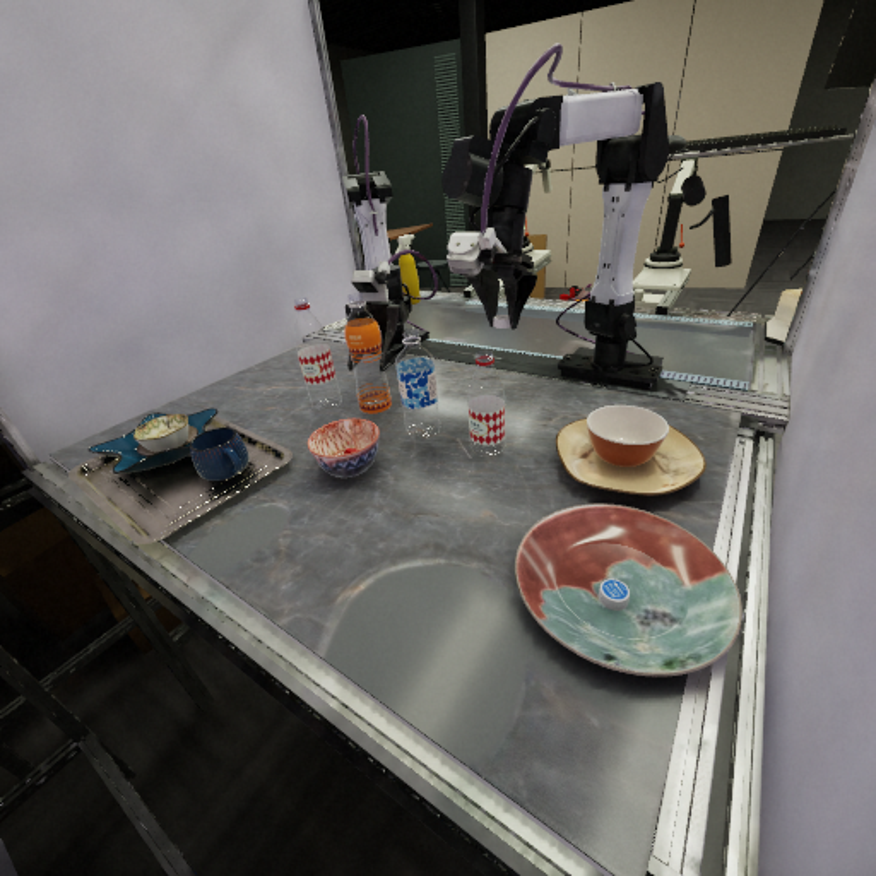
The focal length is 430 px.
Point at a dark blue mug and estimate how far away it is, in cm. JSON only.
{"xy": [221, 454], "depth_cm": 69.0}
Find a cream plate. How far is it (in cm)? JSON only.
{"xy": [574, 452], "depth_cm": 68.0}
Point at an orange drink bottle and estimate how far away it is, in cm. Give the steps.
Pixel: (366, 353)
Endpoints: (354, 294), (379, 413)
Span in the image = √((379 - 354)² + (413 - 294)²) = 122 px
True span ≈ 21.9 cm
Depth = focal length · true span / span in the image = 430 · 21.9 / 122 = 77.2 cm
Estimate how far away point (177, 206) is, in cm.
99.5
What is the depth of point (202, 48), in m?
0.966
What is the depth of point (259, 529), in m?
0.612
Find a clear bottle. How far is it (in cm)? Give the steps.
Pixel: (479, 389)
Endpoints: (484, 349), (488, 456)
Span in the image = √((488 - 484)² + (456 - 349)²) = 107 px
True span ≈ 17.2 cm
Depth = focal length · true span / span in the image = 430 · 17.2 / 107 = 69.1 cm
